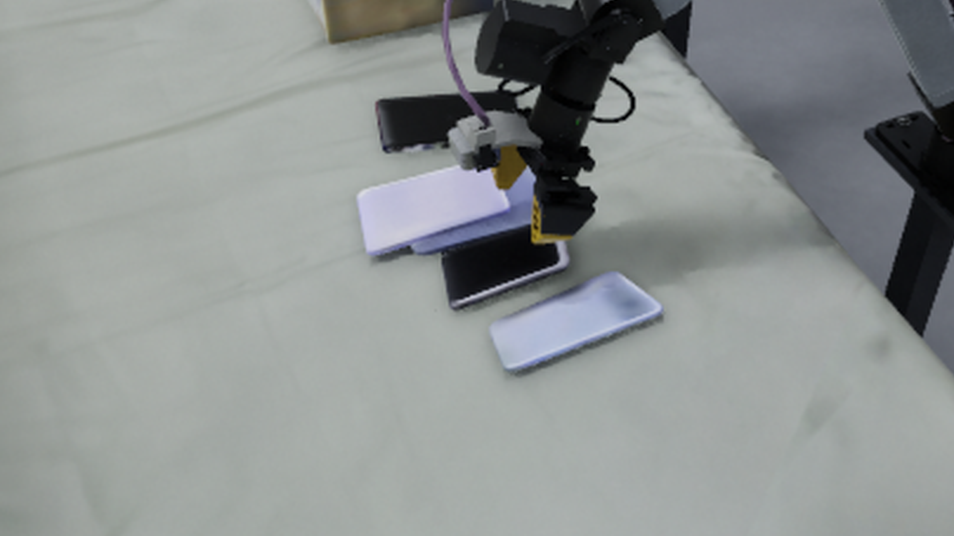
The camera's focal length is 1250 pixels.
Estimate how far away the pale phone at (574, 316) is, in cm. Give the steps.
Actual span ≈ 16.5 cm
Edge pixels: (496, 347), (643, 290)
Span in pixels = √((643 - 496)² + (347 - 290)²) = 158 px
Distance from the camera = focal length · actual span / span in pixels = 1250 · 16.5 / 158 = 130.5 cm
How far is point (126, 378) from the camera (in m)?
1.19
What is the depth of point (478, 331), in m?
1.24
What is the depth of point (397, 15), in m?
1.58
